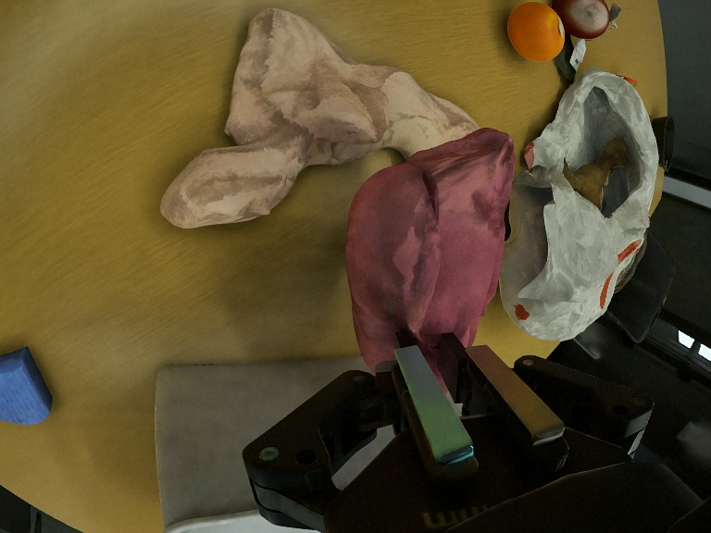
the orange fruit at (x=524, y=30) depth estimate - 26.1 centimetres
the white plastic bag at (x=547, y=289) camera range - 33.0 centimetres
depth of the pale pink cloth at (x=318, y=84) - 18.5 centimetres
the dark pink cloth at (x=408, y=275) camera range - 13.8 centimetres
